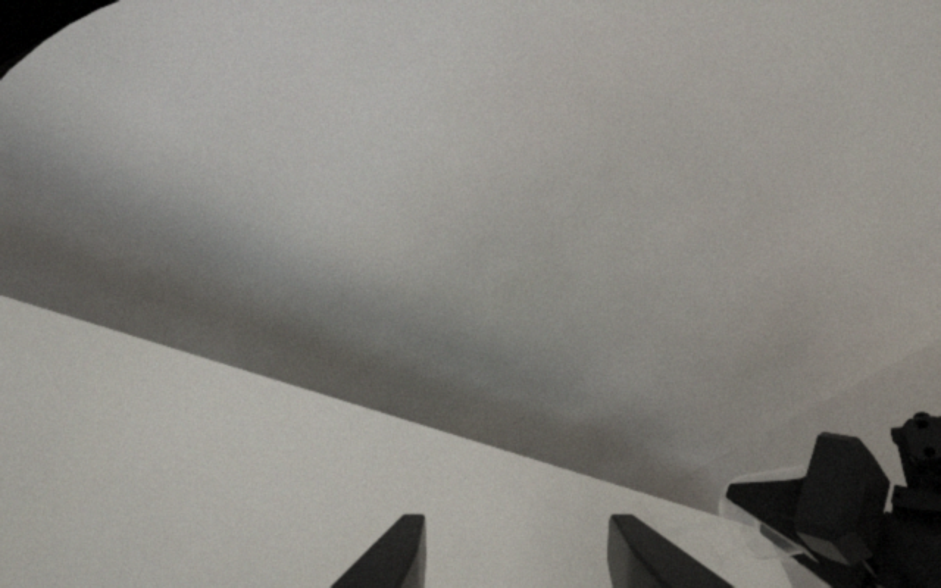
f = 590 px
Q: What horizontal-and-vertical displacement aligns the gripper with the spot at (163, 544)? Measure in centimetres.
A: left: 17.0cm, down: 12.7cm
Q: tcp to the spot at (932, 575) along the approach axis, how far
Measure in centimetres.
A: 18.6cm
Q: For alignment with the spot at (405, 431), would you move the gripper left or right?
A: left
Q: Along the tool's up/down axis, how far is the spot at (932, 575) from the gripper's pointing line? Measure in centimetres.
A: down: 15.1cm
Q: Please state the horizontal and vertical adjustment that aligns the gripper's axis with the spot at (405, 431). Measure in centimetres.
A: left: 6.0cm, down: 13.6cm
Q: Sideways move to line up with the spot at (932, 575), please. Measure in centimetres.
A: right: 24.5cm
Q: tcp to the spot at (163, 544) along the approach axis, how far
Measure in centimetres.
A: 17.9cm
